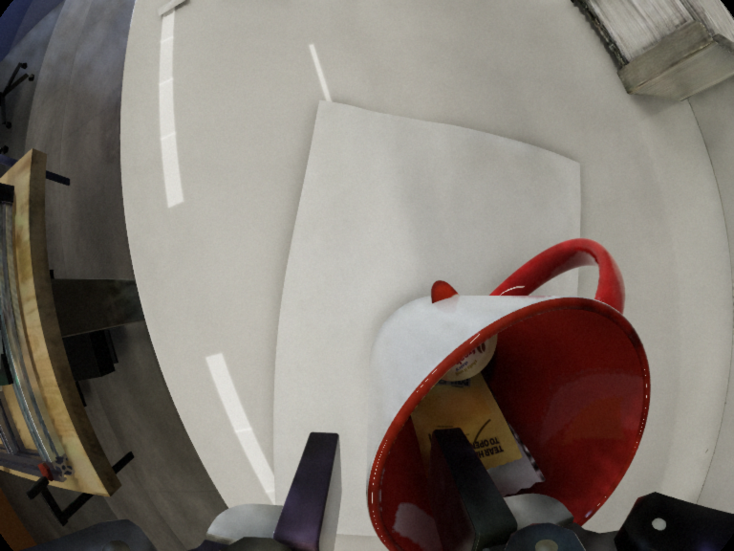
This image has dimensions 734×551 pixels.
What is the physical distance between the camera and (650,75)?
0.14 m

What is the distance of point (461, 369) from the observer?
12.5 centimetres

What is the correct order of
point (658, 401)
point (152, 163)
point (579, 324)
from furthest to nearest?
1. point (658, 401)
2. point (152, 163)
3. point (579, 324)

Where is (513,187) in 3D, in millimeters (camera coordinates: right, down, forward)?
(90, -54, 170)

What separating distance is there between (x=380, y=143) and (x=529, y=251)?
0.11 meters

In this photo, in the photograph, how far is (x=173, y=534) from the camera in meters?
0.99

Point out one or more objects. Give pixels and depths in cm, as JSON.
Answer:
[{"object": "napkin holder", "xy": [651, 77], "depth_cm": 14.4}]

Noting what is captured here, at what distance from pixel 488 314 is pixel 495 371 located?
4.57 inches

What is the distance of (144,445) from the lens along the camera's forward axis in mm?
984

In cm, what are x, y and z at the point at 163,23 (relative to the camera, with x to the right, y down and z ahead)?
(-17.2, -21.3, 15.8)

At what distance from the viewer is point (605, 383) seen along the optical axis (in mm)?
80

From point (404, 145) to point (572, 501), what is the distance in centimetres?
18.9

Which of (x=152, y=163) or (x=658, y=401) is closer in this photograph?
(x=152, y=163)

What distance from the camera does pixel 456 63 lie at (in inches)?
6.73

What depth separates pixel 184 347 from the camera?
0.16 metres

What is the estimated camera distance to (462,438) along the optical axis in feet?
0.20

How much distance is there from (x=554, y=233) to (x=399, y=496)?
0.565 feet

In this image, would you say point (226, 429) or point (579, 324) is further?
point (226, 429)
